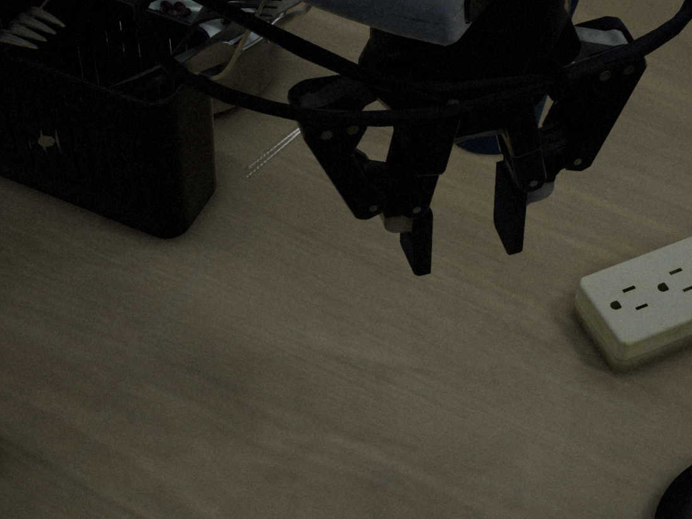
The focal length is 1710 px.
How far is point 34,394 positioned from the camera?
0.870 m

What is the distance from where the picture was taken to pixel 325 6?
532 mm

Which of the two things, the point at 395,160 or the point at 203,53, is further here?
the point at 203,53

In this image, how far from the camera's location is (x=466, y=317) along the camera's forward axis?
2.975 feet

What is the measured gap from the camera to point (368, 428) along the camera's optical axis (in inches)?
33.90

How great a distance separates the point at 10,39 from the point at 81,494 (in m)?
0.224

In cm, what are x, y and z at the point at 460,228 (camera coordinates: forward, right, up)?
(94.6, 6.3, 1.7)

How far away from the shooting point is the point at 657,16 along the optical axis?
3.475ft

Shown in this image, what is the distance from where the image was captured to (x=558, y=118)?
689 millimetres

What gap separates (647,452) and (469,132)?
0.269 metres

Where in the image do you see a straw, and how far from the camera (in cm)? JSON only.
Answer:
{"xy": [254, 170], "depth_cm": 95.9}

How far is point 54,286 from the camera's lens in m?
0.915

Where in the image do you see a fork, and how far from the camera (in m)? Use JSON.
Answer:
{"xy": [25, 17], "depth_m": 0.849}

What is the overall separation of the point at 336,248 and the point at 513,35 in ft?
1.178

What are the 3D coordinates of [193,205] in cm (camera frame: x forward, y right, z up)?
(93.5, -8.3, 2.9)

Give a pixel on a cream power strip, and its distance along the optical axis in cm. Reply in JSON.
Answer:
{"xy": [648, 328], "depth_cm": 87.2}

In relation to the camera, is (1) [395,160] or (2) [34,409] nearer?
(1) [395,160]

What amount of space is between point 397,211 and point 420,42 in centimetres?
10.0

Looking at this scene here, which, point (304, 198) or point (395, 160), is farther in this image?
point (304, 198)

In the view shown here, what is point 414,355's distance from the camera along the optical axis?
89.0cm
